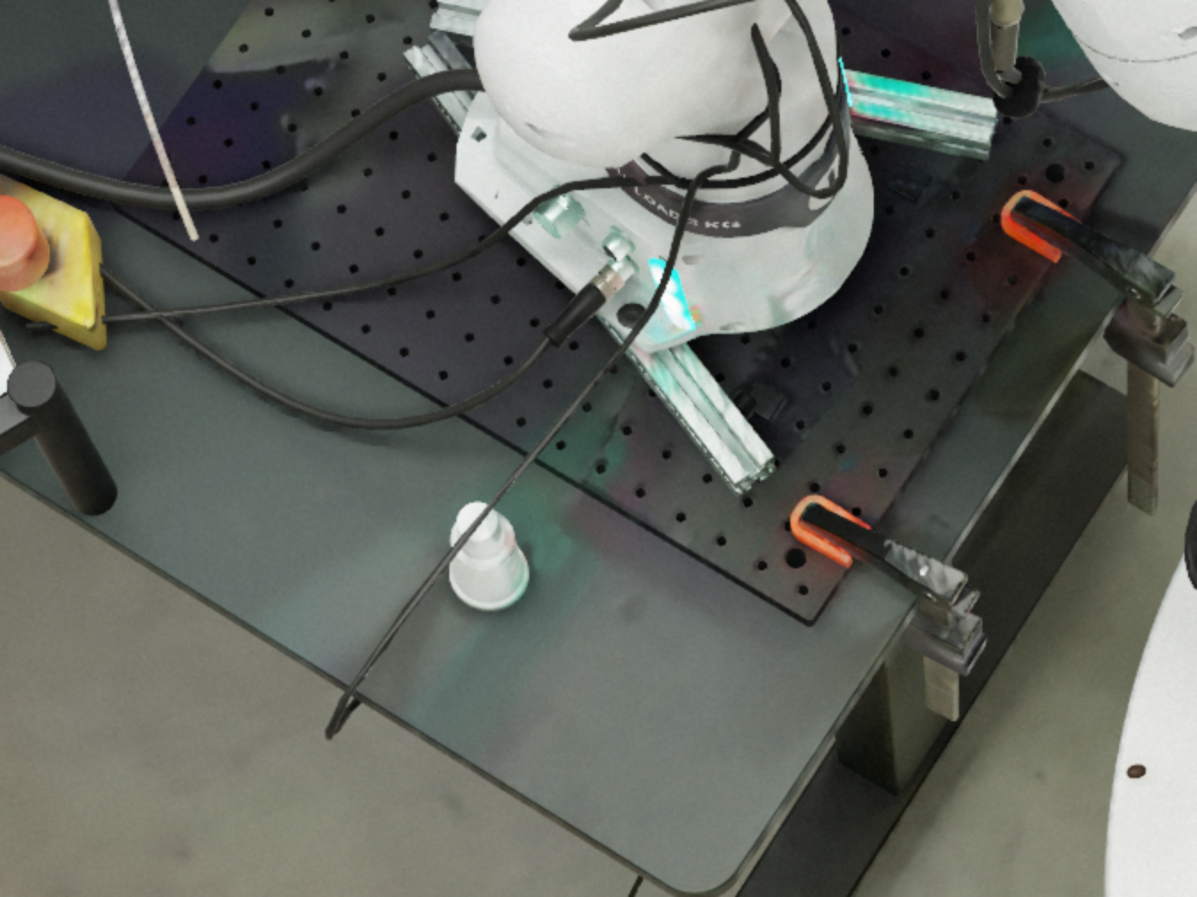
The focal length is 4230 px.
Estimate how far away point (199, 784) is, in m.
3.13
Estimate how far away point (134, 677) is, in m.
3.17
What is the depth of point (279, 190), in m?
2.32
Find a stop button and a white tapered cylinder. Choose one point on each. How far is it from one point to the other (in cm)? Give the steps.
Stop button: at (47, 274), depth ≈ 229.3 cm
White tapered cylinder: at (503, 567), depth ≈ 220.5 cm
Offset across the image ≈ 29.1 cm
Depth offset = 229.3 − 220.5 = 8.8 cm
Total distance = √(offset across the image² + depth offset²) = √(29.1² + 8.8²) = 30.4 cm
